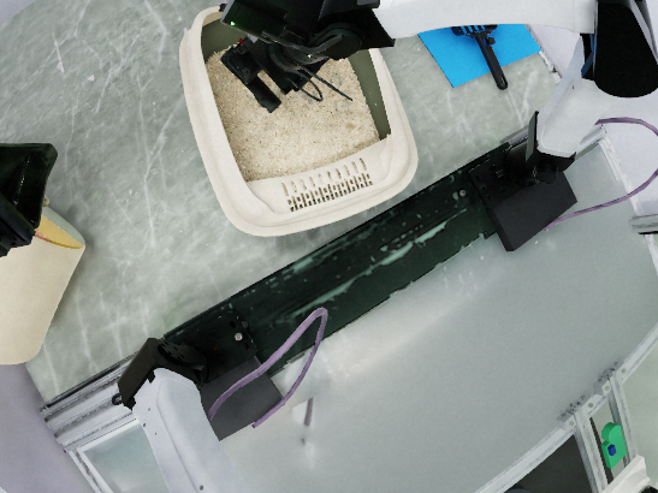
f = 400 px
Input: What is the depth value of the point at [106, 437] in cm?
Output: 50.8
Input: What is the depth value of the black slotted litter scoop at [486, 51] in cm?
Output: 61.8
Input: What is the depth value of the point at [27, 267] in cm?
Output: 34.4
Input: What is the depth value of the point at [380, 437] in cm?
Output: 57.5
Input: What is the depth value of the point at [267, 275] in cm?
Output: 56.1
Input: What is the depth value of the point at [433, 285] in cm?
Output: 59.7
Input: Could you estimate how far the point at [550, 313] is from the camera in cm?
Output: 63.2
